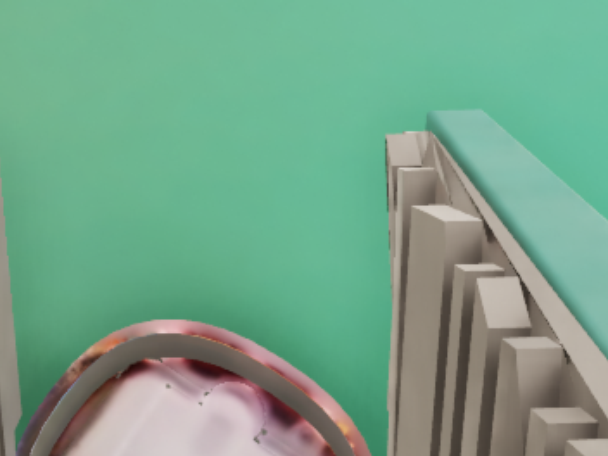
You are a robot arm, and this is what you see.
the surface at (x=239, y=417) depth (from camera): 92mm
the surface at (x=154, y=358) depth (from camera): 96mm
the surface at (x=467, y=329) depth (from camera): 56mm
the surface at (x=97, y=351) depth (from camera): 89mm
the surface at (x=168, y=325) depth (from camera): 90mm
